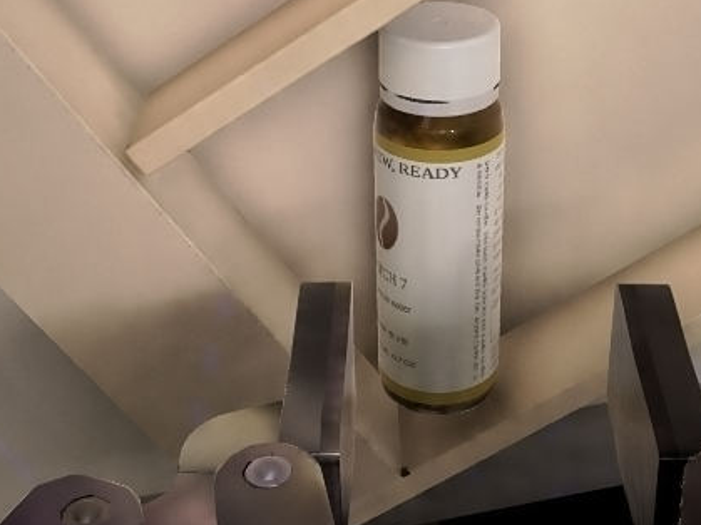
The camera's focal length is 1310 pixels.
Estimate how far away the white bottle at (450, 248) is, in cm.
24.1
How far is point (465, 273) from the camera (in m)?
0.241
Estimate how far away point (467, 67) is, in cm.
22.4
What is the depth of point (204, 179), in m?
0.257
